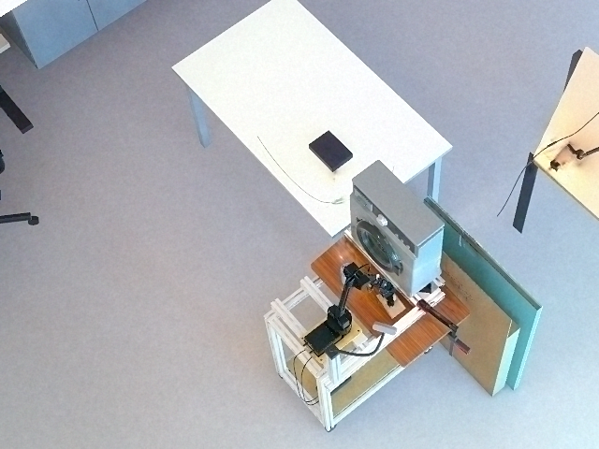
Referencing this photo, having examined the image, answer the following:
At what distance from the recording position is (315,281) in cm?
468.9

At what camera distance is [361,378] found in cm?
507.6

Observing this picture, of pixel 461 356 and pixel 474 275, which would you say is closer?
pixel 474 275

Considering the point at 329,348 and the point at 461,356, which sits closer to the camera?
the point at 329,348

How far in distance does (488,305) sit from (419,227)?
0.503 meters

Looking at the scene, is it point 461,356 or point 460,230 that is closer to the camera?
point 460,230

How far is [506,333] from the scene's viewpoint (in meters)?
4.471

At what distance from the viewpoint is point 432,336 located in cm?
450.4

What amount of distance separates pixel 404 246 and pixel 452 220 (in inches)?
14.29

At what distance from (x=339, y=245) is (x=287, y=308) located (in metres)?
0.351

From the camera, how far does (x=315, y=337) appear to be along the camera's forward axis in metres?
4.424

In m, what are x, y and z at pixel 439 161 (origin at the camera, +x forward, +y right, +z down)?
(5.102, 0.640, -0.289)

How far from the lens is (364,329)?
518.8cm

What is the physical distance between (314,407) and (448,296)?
89.0cm

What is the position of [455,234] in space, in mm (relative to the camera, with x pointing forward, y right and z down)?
(4552, 636, 40)

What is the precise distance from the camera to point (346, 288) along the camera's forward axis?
165.69 inches

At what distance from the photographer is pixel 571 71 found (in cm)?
526.0
